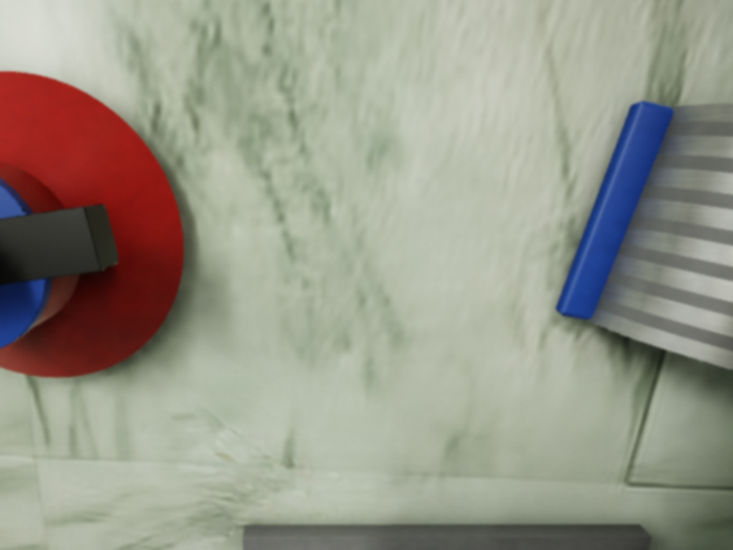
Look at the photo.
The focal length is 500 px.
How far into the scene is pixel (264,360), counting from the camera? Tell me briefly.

The scene depth at pixel (264,360) is 230 millimetres.

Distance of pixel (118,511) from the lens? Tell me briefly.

The photo places pixel (118,511) at a depth of 235 millimetres.

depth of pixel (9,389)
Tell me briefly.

Pixel (9,389) is at a depth of 216 millimetres.

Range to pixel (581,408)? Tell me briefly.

Pixel (581,408) sits 256 millimetres from the camera.

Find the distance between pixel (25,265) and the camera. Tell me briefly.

Pixel (25,265) sits 146 millimetres from the camera.

